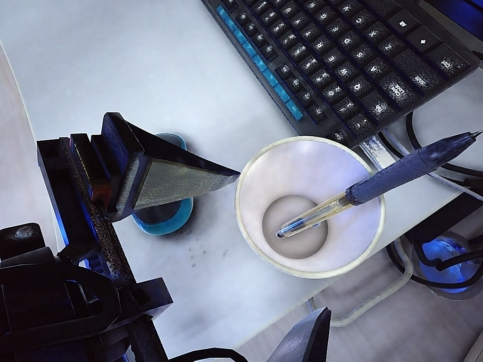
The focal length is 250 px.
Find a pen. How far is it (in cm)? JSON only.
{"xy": [378, 181], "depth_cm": 11.7}
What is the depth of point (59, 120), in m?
0.280
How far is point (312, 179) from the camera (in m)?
0.181
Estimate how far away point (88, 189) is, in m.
0.104
